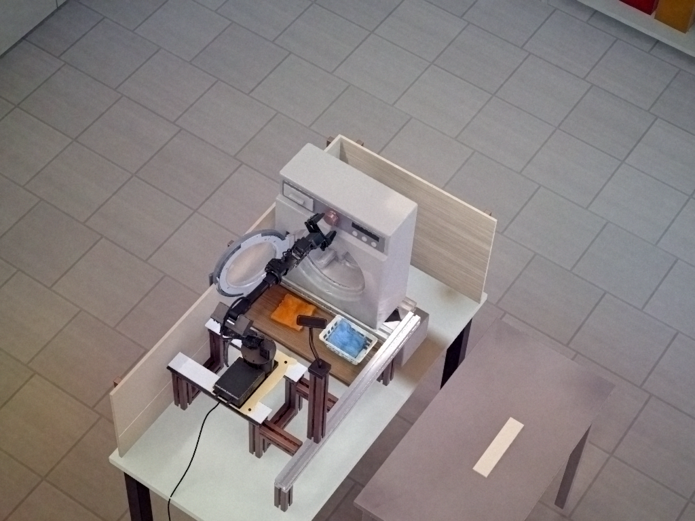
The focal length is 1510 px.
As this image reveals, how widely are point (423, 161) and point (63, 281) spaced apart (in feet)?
4.924

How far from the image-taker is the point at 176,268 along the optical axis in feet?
18.619

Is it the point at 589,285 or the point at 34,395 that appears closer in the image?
the point at 34,395

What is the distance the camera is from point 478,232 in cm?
448.0

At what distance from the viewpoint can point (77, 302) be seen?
5.561 m

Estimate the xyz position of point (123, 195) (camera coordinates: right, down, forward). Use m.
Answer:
(-0.871, -0.254, 5.876)

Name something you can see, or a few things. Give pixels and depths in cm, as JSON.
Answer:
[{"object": "orange cloth", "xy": [288, 308], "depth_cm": 450.5}, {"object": "basket", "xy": [365, 333], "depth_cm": 441.8}, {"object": "washing machine", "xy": [376, 207], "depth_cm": 415.9}]

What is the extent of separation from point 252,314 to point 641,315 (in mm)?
1782

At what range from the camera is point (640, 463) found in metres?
5.255

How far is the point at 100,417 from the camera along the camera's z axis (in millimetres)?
5273

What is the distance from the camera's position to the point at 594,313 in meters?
5.634

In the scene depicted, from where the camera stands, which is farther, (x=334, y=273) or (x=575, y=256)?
(x=575, y=256)

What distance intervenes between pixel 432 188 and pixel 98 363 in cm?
158.8

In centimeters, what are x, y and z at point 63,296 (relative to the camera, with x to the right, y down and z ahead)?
(-104.6, 13.4, 557.5)

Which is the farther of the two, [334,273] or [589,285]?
[589,285]

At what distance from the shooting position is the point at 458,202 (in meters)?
4.441

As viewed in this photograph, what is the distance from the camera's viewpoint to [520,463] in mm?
4391

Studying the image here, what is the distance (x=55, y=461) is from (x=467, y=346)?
1.522 metres
